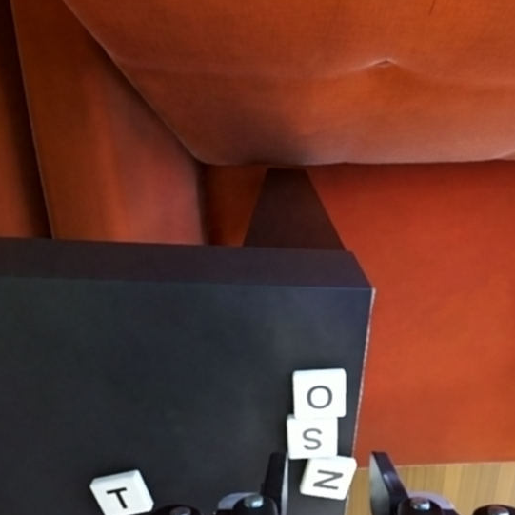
> Should the end effector go left or right so it's aligned with the spot at pixel [67, 101]?
Options: right | left
left
> find the forward offset of the spot at pixel [492, 8] from the fingertips along the approach axis
Options: 7 centimetres | 11 centimetres | 5 centimetres
7 centimetres
> Along the viewing direction, how far away is the spot at pixel [67, 101]?
Options: 21 centimetres | 32 centimetres
32 centimetres
> How should I move, left or right, to get my gripper in line with the spot at pixel [492, 8]?
Options: left | right
right
